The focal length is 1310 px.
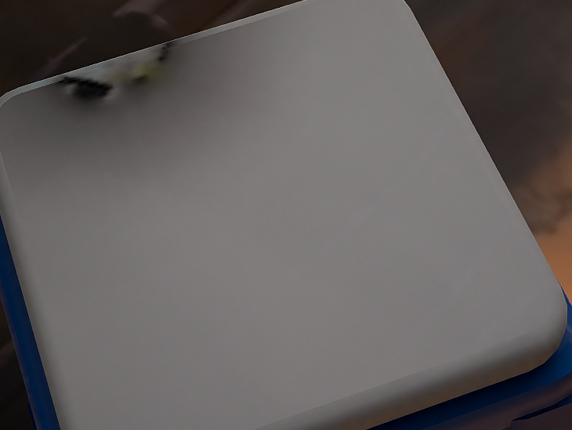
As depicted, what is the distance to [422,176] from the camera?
68.5 centimetres

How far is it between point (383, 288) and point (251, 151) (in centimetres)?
10.9

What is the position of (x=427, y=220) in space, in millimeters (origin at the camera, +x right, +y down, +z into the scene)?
(72, 3, 671)

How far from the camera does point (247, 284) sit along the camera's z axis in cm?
65.6

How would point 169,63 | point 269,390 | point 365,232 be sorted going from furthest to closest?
point 169,63 → point 365,232 → point 269,390

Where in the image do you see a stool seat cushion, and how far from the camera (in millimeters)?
(239,173), 692 millimeters

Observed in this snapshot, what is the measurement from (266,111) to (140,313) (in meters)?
0.137

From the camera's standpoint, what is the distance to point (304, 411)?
2.027ft

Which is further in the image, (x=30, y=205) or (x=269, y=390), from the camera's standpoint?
(x=30, y=205)

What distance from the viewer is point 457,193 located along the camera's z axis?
67.8cm

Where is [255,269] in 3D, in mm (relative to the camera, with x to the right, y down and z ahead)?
(-15, 27, 660)

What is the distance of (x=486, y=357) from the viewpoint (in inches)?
24.76

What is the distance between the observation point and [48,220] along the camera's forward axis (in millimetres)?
683

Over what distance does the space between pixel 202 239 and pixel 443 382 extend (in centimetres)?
14.3

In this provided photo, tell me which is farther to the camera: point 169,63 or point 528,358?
point 169,63

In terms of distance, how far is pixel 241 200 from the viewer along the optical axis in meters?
0.683

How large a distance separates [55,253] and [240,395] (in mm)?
126

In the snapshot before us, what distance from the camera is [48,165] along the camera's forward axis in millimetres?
701
